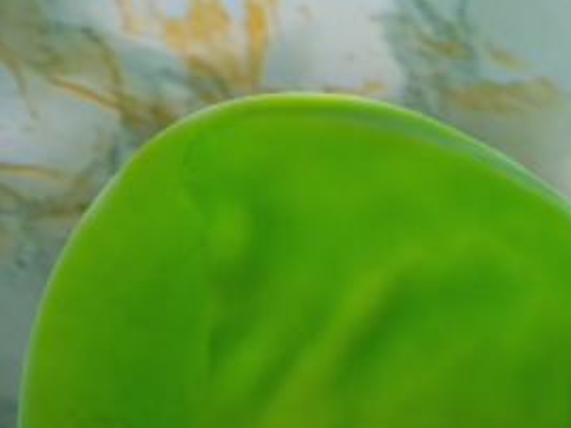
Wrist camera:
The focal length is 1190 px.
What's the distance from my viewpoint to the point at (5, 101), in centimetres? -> About 18.0 cm
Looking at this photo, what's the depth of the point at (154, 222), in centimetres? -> About 12.1 cm
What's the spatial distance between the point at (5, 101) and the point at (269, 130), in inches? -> About 2.7 in
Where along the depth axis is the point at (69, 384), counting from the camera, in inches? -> About 4.8 in
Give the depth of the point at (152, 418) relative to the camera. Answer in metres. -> About 0.114 m
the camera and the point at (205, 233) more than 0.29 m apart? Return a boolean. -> False
